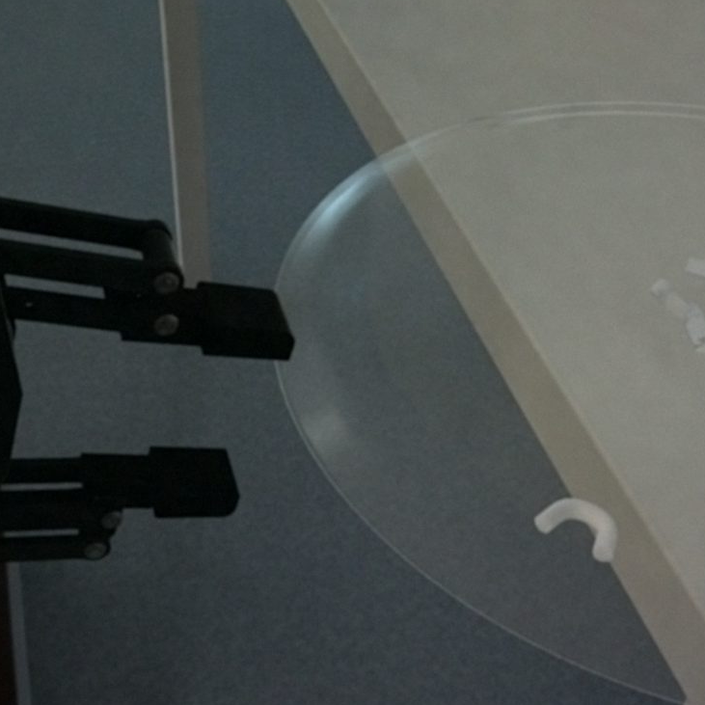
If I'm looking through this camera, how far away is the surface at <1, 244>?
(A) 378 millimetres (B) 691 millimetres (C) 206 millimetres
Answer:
C
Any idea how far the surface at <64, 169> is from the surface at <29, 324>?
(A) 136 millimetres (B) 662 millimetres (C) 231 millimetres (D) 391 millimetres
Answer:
D
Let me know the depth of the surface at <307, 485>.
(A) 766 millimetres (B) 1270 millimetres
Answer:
B
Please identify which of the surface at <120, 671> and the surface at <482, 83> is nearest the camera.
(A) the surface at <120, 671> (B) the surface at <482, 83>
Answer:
B
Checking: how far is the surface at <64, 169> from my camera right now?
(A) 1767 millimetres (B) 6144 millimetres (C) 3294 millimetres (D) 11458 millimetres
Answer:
A
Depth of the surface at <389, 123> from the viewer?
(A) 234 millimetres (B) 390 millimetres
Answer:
B
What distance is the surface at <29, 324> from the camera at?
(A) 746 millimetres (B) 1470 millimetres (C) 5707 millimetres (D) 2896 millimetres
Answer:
B
